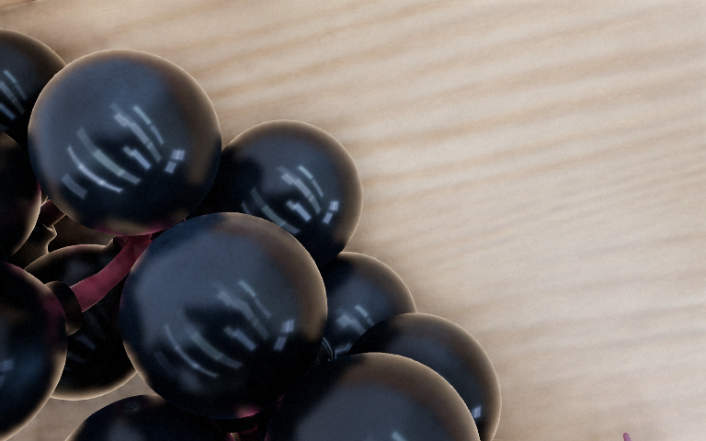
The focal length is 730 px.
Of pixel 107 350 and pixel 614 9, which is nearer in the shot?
pixel 107 350

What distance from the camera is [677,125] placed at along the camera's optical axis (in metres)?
0.118

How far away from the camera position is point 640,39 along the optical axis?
11.7cm

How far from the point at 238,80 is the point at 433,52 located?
0.032 metres

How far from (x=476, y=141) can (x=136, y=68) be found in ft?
0.199

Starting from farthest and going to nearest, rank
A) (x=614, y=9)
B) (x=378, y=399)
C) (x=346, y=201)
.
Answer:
(x=614, y=9)
(x=346, y=201)
(x=378, y=399)

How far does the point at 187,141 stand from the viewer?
0.075 m

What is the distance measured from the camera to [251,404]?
69mm

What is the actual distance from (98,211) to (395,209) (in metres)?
0.055

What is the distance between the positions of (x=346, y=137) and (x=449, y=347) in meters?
0.046

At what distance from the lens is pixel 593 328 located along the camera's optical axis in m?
0.121

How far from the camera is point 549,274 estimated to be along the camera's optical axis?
0.120 meters

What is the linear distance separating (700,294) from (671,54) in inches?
1.56

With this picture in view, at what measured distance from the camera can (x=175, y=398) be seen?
6.8 centimetres

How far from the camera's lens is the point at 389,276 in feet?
0.318

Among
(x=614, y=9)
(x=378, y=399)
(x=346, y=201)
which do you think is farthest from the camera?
(x=614, y=9)

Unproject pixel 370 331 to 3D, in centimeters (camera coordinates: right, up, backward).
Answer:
(0.2, -1.4, -8.9)

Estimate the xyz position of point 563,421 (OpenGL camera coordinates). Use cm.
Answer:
(3.5, -3.4, -12.3)

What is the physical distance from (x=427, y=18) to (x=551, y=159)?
30mm

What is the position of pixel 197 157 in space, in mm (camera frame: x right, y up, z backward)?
(-16, 7, -76)

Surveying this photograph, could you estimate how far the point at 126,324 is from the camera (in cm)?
6.8

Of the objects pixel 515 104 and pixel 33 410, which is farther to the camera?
pixel 515 104

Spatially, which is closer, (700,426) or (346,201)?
(346,201)
